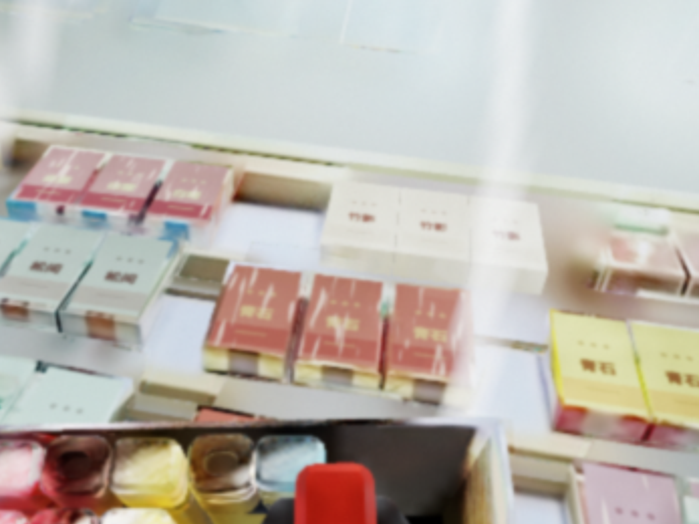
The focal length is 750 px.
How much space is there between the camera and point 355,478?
0.09m

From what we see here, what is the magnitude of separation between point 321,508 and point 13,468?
65 millimetres

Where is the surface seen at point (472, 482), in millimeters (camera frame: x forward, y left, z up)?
(154, -24, -44)

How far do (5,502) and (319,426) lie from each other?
0.181 ft

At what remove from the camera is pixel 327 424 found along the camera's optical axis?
129 millimetres

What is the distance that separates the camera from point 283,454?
12.6 cm

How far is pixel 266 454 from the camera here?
12.6 centimetres

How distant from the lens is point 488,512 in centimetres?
14.0

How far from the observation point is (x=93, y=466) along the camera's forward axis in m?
0.12

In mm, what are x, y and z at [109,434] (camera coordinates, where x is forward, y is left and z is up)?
(130, 42, -30)

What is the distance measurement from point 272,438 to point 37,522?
0.131 feet

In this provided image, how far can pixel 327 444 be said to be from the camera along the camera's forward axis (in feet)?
0.46

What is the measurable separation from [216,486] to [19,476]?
0.109 ft

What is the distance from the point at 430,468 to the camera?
0.15m

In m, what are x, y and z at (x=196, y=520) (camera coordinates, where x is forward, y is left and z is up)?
(0.148, 0.030, -0.051)

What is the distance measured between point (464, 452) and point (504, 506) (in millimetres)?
19

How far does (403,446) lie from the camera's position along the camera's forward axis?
0.463 ft
